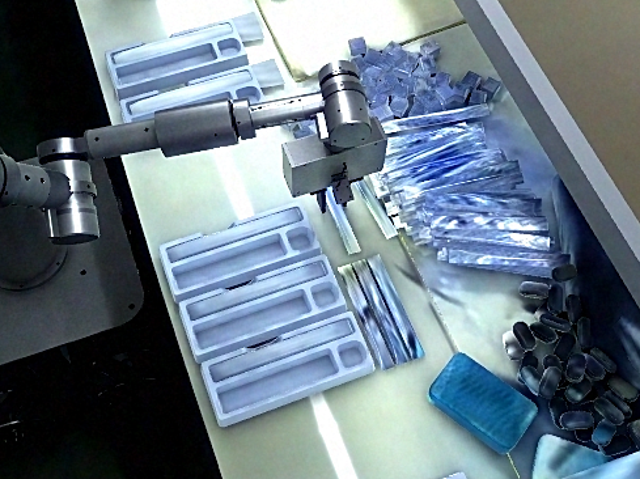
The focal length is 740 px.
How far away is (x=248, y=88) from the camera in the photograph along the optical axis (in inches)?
51.61

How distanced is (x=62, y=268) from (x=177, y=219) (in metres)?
0.554

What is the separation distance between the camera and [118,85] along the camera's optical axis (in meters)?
1.301

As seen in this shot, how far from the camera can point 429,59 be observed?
1.314 m

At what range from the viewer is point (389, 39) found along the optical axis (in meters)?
1.355

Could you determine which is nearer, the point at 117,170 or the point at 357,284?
the point at 357,284

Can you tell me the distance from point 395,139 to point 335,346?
0.389m

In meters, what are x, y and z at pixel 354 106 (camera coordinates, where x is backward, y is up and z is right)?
(-0.898, 0.160, 0.041)

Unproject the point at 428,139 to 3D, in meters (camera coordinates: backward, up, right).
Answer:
(-1.235, 0.166, 0.181)

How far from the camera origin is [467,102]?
1.291 meters

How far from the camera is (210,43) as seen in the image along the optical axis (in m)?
1.353

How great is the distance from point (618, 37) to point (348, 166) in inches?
16.50

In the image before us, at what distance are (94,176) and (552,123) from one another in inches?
49.48

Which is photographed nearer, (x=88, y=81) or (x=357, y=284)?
(x=357, y=284)

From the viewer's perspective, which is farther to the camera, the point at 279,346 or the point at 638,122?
the point at 279,346

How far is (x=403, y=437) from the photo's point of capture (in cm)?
104.8

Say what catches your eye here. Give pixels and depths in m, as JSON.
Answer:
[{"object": "pale blue plastic tray", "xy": [144, 72], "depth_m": 1.348}]

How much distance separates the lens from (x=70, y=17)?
2.386 meters
